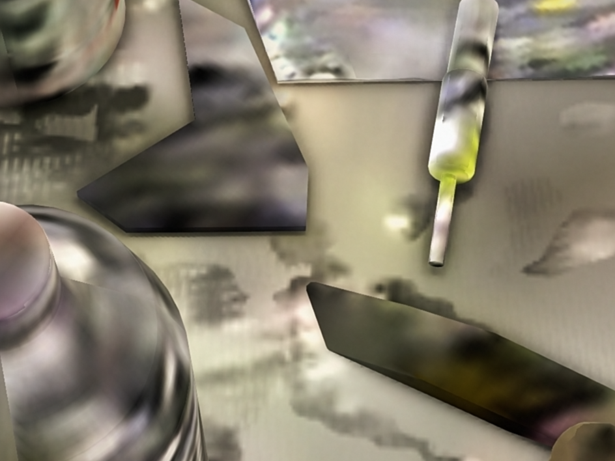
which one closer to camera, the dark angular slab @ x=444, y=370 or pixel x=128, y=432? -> Pixel x=128, y=432 is closer to the camera.
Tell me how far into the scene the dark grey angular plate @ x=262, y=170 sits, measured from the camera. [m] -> Maybe 0.788 m.
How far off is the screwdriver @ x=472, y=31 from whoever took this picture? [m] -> Around 0.803 m.
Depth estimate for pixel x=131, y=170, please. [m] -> The depth is 0.787 m.
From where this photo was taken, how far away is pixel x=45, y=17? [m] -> 0.750 m.
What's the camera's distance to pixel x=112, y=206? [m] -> The depth is 0.780 m.
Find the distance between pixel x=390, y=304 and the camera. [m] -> It's 0.763 m away.
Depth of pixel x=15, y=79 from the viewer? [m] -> Looks like 0.783 m.
